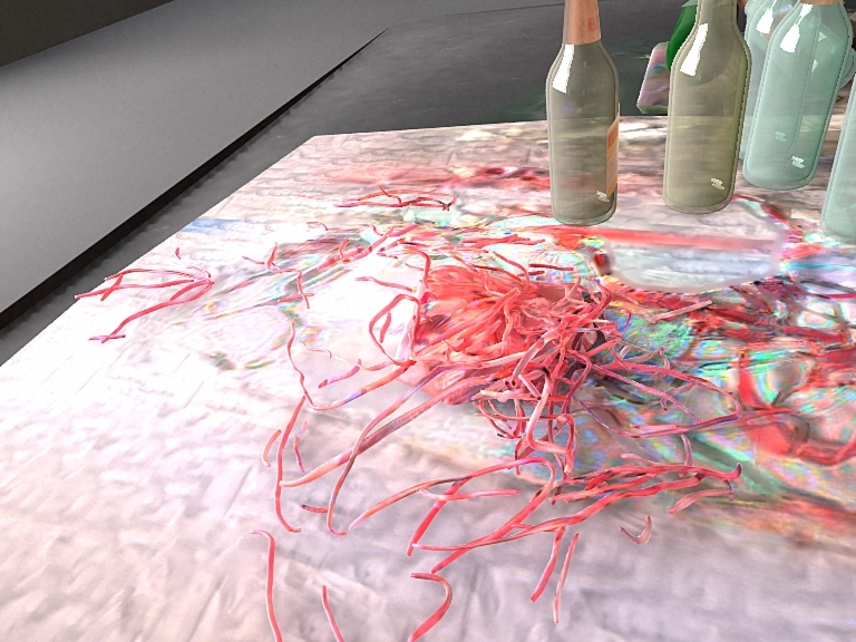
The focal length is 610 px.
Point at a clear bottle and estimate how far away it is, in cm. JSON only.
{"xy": [591, 188], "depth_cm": 65.2}
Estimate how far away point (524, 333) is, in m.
0.499
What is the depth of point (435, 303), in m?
0.570
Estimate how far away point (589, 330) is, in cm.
45.3
